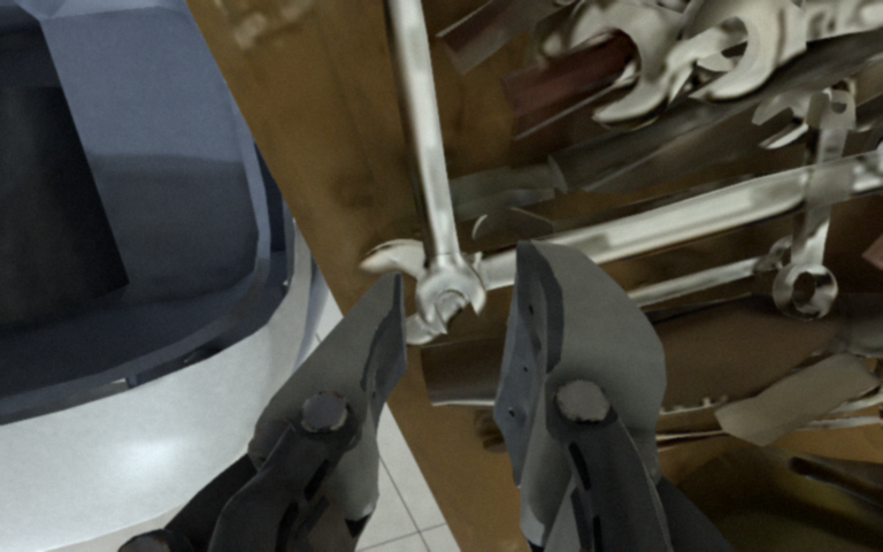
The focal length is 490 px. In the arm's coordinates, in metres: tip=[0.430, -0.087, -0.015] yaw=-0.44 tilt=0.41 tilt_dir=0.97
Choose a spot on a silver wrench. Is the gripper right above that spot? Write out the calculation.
Silver wrench: pixel (438, 227)
Where the gripper would land: (446, 226)
Gap right in the picture ≈ -0.003 m
Gap up in the picture ≈ 0.000 m
Picture right, in the arm's axes = (cos(yaw), sin(yaw)) = (cos(-0.44), sin(-0.44)) = (0.905, -0.426)
Picture up, in the arm's axes = (-sin(yaw), cos(yaw)) = (0.426, 0.905)
Move = gap right × picture right + gap up × picture up = -0.003 × (0.905, -0.426) + 0.000 × (0.426, 0.905) = (-0.003, 0.001) m
Goal = tip + move = (0.430, -0.087) + (-0.003, 0.001) = (0.427, -0.086) m
Distance to move = √((-0.003)² + 0.001²) = 0.003 m
Lined up (within 0.02 m)? 0.003 < 0.02, so yes
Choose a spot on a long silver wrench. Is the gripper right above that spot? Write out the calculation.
Long silver wrench: pixel (774, 190)
Where the gripper would land: (446, 226)
Gap right in the picture ≈ 0.123 m
Gap up in the picture ≈ 0.015 m
Picture right, in the arm's axes = (cos(yaw), sin(yaw)) = (cos(-0.44), sin(-0.44)) = (0.905, -0.426)
Picture up, in the arm's axes = (-sin(yaw), cos(yaw)) = (0.426, 0.905)
Move = gap right × picture right + gap up × picture up = 0.123 × (0.905, -0.426) + 0.015 × (0.426, 0.905) = (0.118, -0.039) m
Goal = tip + move = (0.430, -0.087) + (0.118, -0.039) = (0.548, -0.126) m
Distance to move = √(0.118² + (-0.039)²) = 0.124 m
Lined up (within 0.02 m)? 0.124 ≥ 0.02, so no
